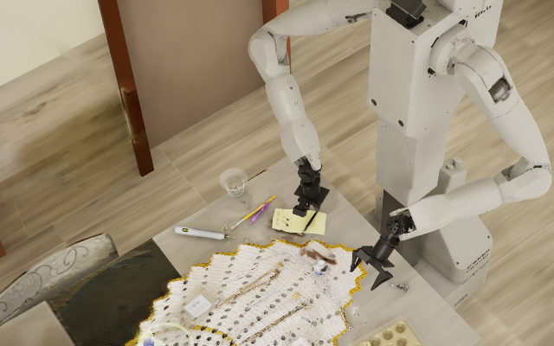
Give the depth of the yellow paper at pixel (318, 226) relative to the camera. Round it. 11 ft
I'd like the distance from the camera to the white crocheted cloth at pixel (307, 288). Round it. 10 ft
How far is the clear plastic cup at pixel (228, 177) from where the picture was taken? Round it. 11 ft
